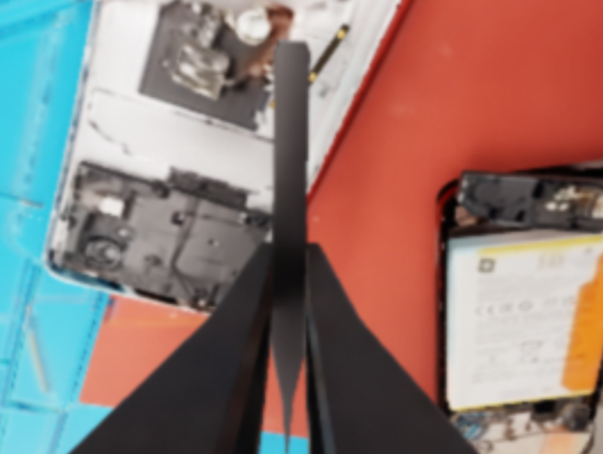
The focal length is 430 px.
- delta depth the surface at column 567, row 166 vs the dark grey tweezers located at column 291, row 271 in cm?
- about 3.5 centimetres
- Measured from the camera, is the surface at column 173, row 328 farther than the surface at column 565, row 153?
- yes
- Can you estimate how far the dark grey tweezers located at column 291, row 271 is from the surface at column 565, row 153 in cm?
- about 10.4 centimetres
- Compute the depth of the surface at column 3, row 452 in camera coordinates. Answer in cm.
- about 25.5 centimetres
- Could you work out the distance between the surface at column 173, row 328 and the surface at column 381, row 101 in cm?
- about 12.2 centimetres
